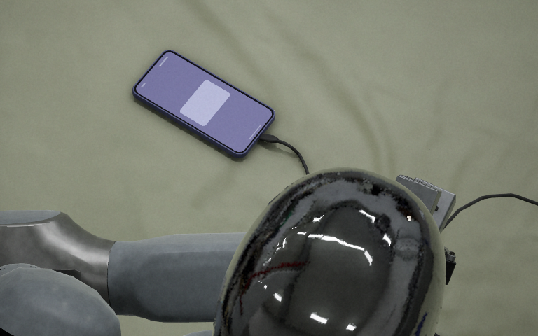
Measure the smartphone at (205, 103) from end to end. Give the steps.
Physical size ≈ 16.7 cm
Opposite edges: (147, 69), (259, 136)
Apparent size = √((259 − 147)² + (136 − 69)²) = 131 px
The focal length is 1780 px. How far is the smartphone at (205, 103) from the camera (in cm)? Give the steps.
Distance = focal length × physical size ÷ apparent size = 1780 × 16.7 ÷ 131 = 226.9 cm
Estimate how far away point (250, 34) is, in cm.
225.4
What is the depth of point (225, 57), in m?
2.234
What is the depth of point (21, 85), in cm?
219.4
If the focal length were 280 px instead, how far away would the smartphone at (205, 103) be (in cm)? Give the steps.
Distance = focal length × physical size ÷ apparent size = 280 × 16.7 ÷ 131 = 35.7 cm
